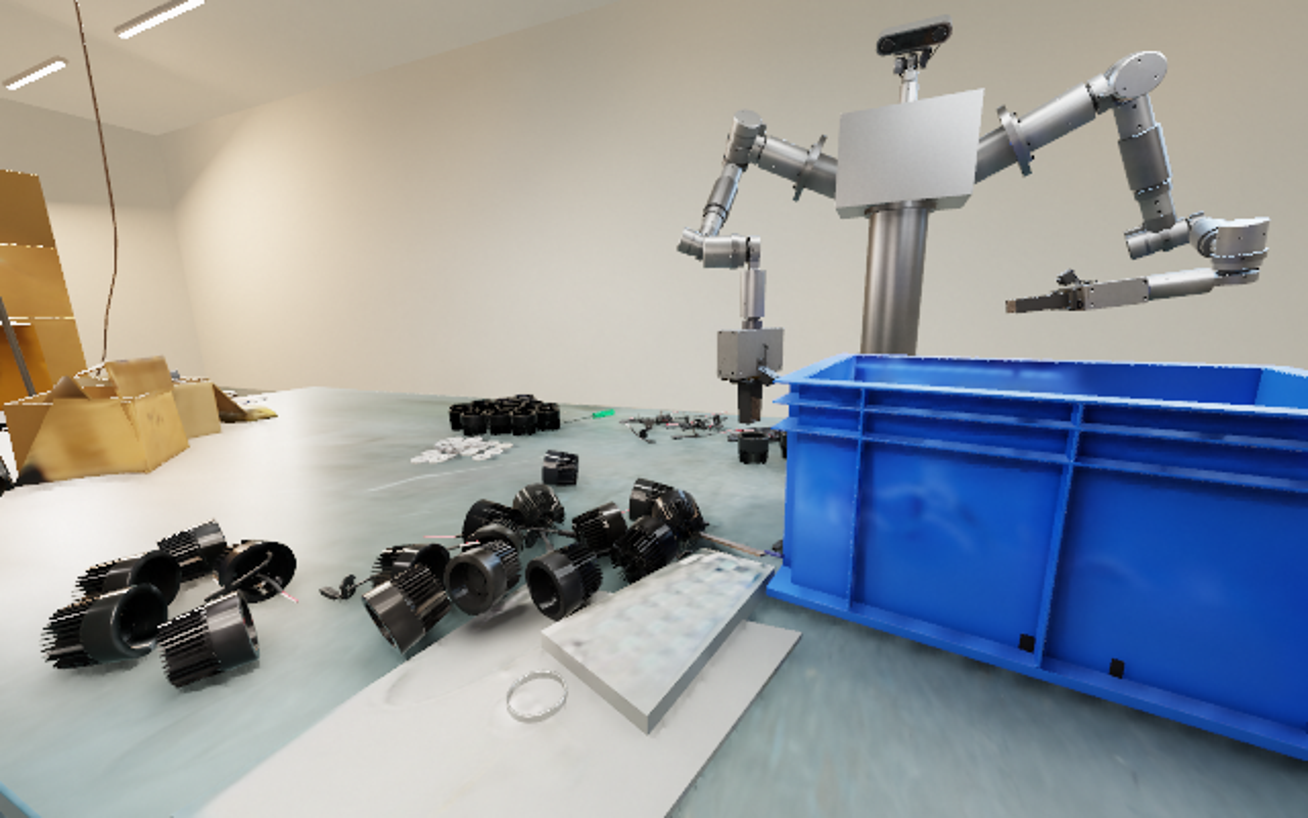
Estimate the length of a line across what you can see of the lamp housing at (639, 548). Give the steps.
Physical size ≈ 7.4 cm
Opposite edges: (611, 563), (672, 532)
Size in the image = √((672 − 611)² + (563 − 532)²) = 68 px
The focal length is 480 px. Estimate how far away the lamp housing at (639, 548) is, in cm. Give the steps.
Depth = focal length × physical size / size in the image = 480 × 7.4 / 68 = 52.2 cm
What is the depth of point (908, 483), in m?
0.402
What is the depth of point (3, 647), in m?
0.429
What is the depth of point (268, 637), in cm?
43.6
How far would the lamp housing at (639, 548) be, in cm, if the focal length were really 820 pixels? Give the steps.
Depth = focal length × physical size / size in the image = 820 × 7.4 / 68 = 89.2 cm
